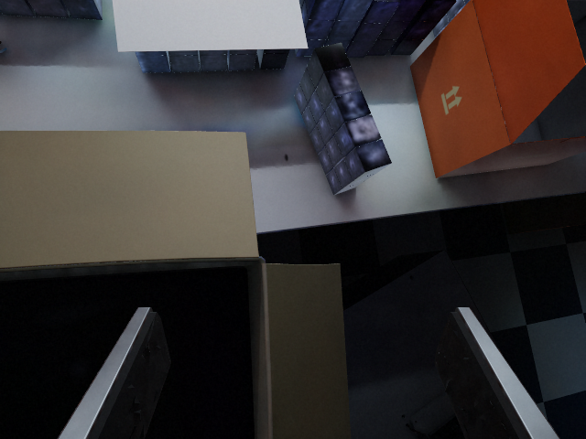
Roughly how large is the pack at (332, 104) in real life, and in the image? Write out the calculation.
Actual size ≈ 19.6 cm
Opposite edges: (312, 53), (363, 181)
Size in the image = √((363 - 312)² + (181 - 53)²) = 138 px
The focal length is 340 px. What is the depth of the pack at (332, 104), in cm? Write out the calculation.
Depth = focal length × actual size / size in the image = 340 × 19.6 / 138 = 48.3 cm
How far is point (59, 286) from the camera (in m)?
0.436
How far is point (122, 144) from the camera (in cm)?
36.8
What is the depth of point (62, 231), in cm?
30.5
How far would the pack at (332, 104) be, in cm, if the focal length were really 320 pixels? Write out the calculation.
Depth = focal length × actual size / size in the image = 320 × 19.6 / 138 = 45.4 cm
